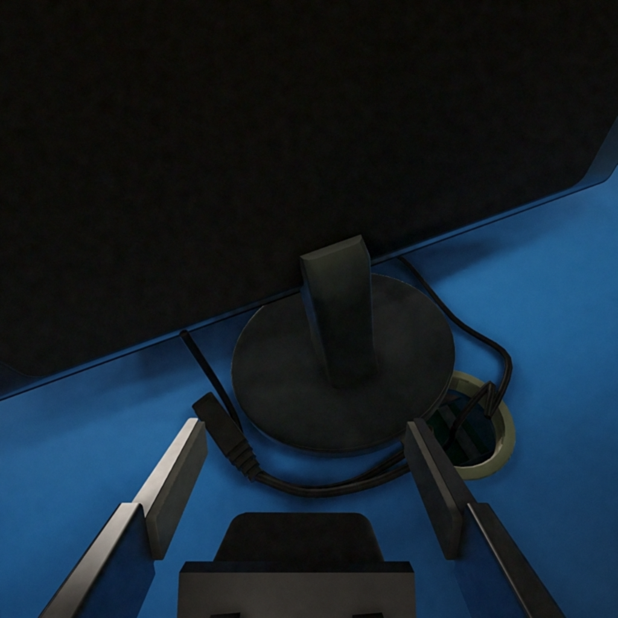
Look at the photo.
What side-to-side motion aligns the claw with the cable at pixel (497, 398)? 5 inches right
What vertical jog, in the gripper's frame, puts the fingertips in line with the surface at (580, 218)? 4 inches up
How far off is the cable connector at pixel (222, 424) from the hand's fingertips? 3 inches
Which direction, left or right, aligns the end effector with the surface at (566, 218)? right
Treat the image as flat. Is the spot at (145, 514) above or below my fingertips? below
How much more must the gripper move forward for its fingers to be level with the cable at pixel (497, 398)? 2 inches
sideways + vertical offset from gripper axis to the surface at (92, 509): 5 inches left / 3 inches down
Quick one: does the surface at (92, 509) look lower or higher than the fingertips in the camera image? lower
